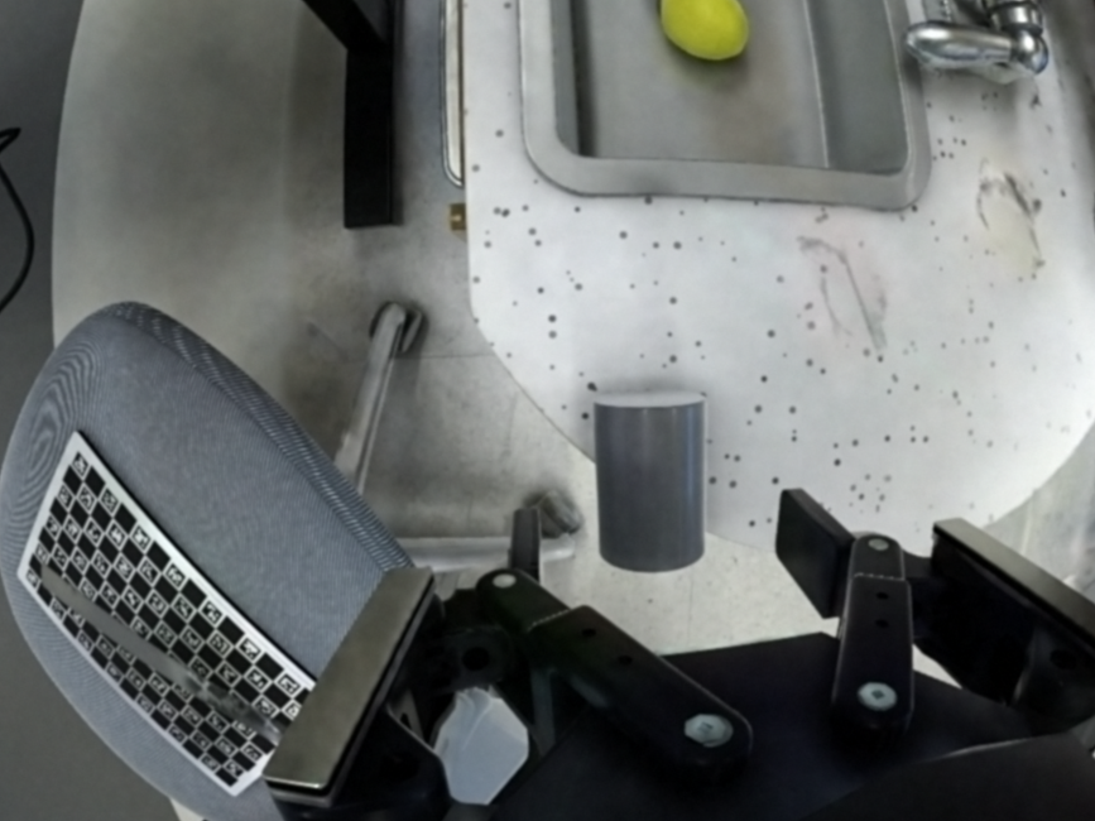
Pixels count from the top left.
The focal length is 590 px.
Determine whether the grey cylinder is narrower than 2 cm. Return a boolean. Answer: false
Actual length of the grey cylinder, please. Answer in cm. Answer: 6.9 cm
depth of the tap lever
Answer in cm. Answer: 17.0 cm
